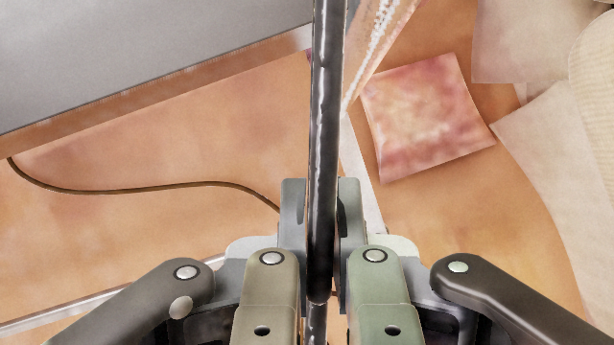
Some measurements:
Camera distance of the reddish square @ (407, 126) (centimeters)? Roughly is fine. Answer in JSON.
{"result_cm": 88}
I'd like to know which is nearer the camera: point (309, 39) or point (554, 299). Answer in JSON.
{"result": "point (309, 39)"}
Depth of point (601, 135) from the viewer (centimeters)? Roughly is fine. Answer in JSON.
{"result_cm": 54}
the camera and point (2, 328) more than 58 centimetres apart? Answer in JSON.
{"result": true}
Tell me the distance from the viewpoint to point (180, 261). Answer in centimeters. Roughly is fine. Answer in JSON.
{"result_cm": 16}
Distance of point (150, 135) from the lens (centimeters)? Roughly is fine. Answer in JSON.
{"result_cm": 92}
